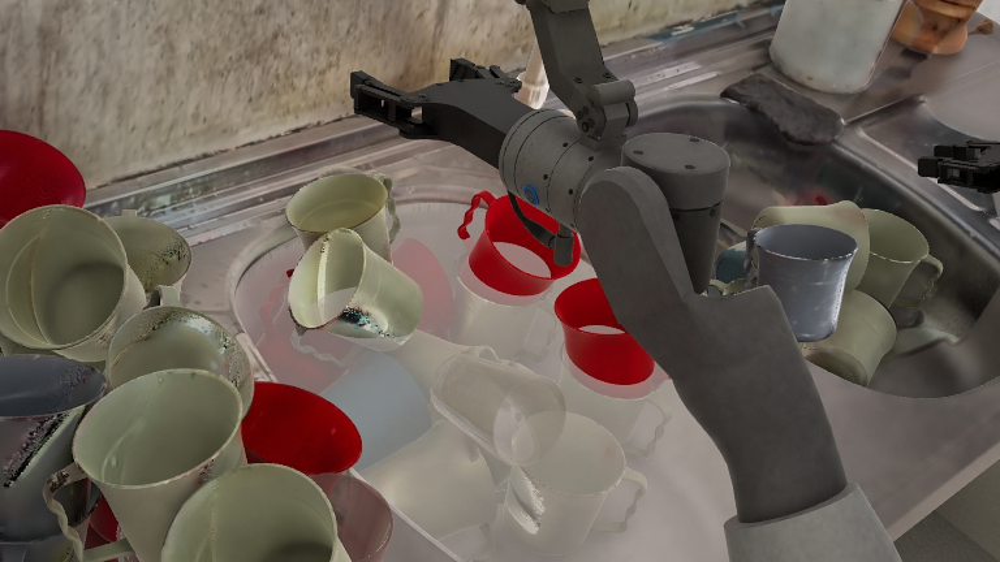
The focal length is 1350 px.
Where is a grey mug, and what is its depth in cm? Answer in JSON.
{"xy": [810, 280], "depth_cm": 113.8}
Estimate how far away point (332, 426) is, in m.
0.861
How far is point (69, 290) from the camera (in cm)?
87.6
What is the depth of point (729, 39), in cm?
155.0
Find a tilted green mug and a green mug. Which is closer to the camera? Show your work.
Tilted green mug: at (392, 308), depth: about 104.8 cm
Green mug: at (180, 448), depth: about 74.8 cm
Comparison: 74.8 < 104.8
Closer to the camera: green mug
